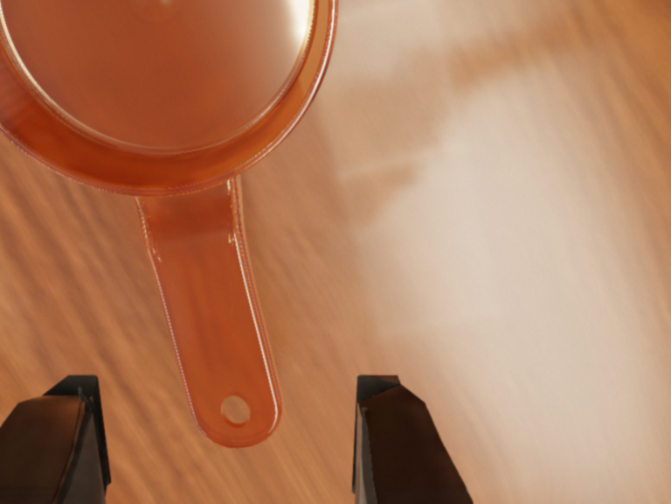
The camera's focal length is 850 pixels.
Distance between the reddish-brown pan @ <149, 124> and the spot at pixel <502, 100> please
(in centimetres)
Approximately 8.4cm.
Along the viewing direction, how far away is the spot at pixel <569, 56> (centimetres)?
Approximately 20.1cm.
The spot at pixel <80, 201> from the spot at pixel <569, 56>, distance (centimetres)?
Approximately 12.4cm.
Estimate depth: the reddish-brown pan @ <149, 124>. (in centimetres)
Approximately 20.3cm.
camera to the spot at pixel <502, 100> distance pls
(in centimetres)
Approximately 20.4cm.
